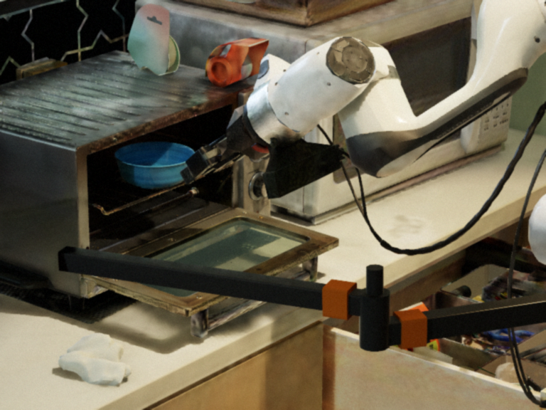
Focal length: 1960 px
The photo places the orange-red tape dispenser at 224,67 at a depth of 9.6 feet.
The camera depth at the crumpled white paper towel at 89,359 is 8.4 feet.
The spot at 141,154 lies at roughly 9.4 feet from the camera.
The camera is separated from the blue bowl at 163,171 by 9.1 feet.
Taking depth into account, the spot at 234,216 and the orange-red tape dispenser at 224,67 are 0.7 feet apart.
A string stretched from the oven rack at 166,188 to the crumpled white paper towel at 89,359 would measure 1.1 feet.
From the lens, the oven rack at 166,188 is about 9.2 feet away.
